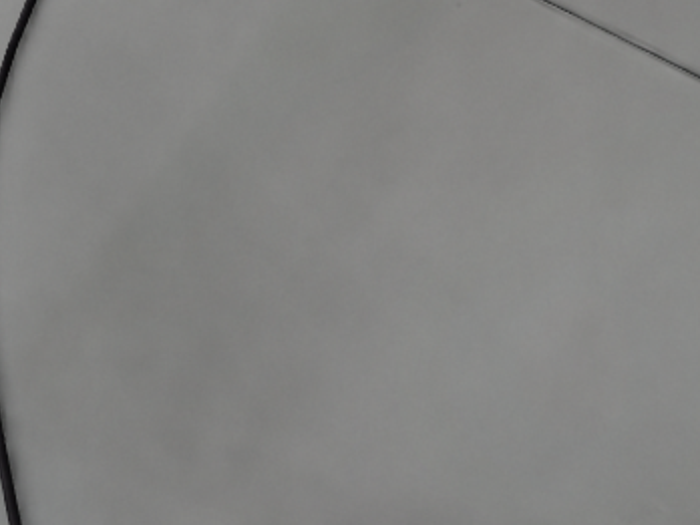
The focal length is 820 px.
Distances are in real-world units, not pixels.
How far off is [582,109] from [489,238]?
0.045 metres

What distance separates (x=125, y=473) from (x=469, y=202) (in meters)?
0.157

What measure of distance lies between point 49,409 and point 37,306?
0.169 ft

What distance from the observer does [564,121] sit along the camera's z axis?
9.86 inches

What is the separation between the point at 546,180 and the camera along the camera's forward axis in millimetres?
246

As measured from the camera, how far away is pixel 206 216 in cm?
32.1

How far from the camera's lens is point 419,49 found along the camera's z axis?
0.292m

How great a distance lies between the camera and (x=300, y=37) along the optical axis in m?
0.327

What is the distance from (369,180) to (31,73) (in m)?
0.234

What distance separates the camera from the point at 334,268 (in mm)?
277

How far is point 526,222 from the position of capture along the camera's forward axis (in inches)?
9.63

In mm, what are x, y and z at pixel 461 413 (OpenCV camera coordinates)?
(32, 43, 232)

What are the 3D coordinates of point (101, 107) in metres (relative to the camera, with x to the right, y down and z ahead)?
(-0.113, -0.069, 0.385)

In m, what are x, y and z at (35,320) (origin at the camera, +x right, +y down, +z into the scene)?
(-0.138, 0.026, 0.357)

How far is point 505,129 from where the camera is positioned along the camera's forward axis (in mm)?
261

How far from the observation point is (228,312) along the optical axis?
0.972 feet
